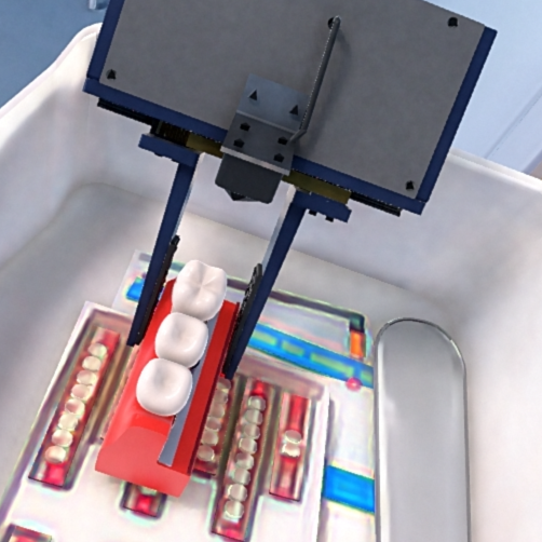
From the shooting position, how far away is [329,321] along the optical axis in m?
0.38

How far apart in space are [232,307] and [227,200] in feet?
0.31

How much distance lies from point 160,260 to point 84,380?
6.9 cm

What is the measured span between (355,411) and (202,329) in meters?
0.13

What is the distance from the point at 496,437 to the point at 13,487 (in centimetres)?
23.2

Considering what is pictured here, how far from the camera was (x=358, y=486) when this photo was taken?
1.053 feet

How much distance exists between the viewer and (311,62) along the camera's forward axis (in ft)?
0.85

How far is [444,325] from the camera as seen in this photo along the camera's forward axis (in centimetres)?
40.4

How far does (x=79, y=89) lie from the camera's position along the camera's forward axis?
0.32 m

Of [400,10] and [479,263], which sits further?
[479,263]

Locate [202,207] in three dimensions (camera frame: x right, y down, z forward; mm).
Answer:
(-42, -39, 391)

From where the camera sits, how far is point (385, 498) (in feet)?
1.04

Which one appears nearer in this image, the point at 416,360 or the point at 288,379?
the point at 288,379

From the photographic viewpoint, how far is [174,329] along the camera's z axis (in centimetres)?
24.6

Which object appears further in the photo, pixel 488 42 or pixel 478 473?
pixel 478 473

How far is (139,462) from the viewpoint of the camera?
25.8 centimetres

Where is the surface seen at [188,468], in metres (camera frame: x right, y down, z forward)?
(-0.033, 0.078, 0.259)

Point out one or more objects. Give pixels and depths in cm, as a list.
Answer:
- gray case [430,460]: 33.7 cm
